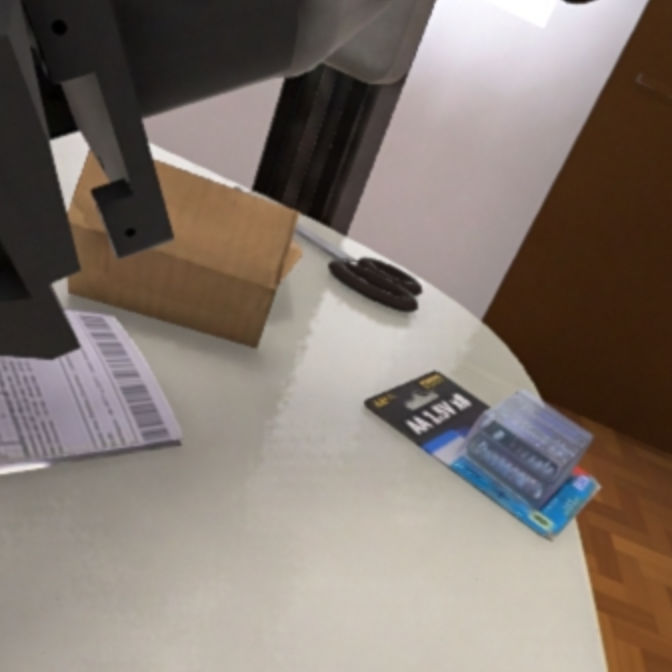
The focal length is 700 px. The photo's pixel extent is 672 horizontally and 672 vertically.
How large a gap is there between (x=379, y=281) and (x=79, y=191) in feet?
0.838

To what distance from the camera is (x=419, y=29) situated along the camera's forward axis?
65.2cm

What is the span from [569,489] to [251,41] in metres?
0.300

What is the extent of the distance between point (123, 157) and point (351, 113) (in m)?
0.637

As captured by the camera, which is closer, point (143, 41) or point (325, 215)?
point (143, 41)

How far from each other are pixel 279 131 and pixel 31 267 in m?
0.683

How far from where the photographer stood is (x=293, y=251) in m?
0.423

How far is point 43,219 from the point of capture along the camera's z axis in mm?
125

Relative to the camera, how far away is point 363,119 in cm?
76.4

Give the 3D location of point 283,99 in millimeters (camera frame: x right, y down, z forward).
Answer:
(-53, -241, 771)

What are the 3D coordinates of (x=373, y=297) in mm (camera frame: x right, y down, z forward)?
(27, -26, 512)

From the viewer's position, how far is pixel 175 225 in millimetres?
339

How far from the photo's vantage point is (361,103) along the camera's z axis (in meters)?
0.745

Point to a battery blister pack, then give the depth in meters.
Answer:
(523,433), 0.352 meters

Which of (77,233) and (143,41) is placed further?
(77,233)

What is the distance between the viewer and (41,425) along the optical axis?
10.44 inches

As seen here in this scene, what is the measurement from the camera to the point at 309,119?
0.771m

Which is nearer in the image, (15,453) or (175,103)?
(175,103)
